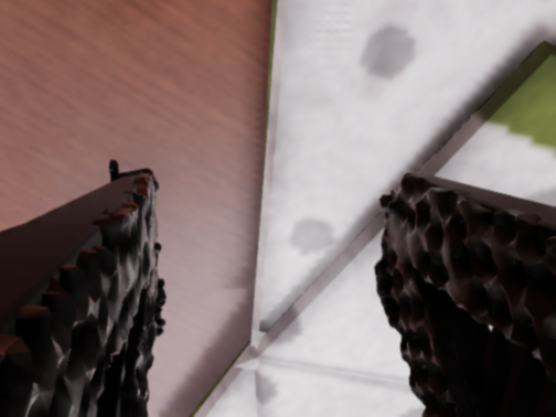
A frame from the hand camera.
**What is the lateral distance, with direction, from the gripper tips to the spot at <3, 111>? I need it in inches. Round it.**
2 in to the left

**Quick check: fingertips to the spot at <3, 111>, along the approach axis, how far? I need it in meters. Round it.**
0.03 m

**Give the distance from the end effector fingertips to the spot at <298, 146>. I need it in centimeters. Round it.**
2 cm

